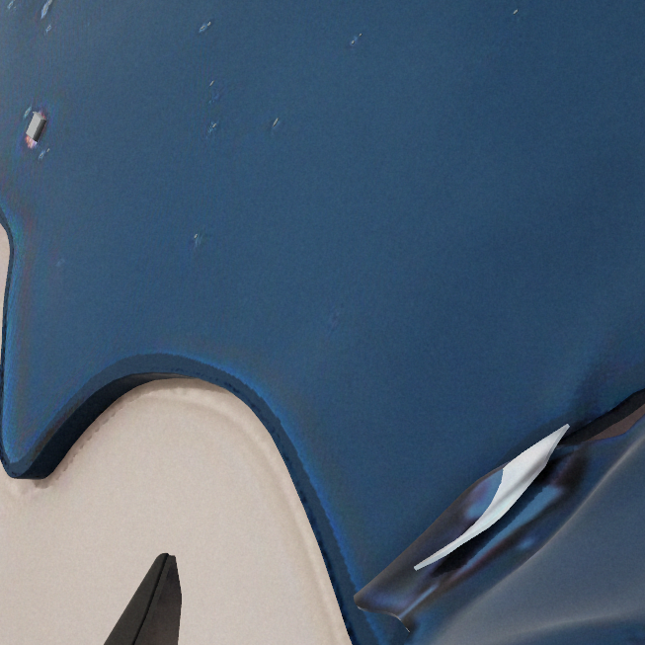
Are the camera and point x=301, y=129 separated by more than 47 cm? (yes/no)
No.

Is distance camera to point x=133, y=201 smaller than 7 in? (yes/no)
No.

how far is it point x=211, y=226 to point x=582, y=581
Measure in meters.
0.223 m.

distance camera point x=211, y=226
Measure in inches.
11.8 in.

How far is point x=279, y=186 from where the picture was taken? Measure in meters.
0.280 m.

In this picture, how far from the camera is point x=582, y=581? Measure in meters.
0.110 m.

